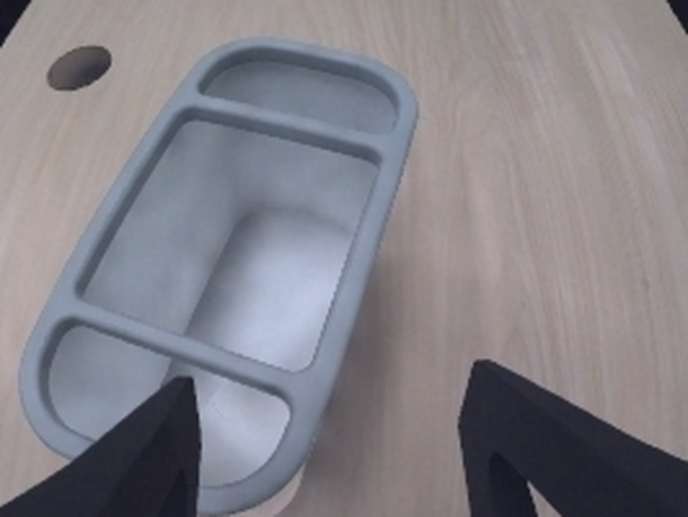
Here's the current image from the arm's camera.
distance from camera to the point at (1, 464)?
200 mm

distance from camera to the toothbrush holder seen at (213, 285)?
243 mm

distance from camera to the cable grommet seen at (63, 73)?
325 mm

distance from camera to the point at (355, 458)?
218 mm

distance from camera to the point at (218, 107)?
161 mm

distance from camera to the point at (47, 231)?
263 mm

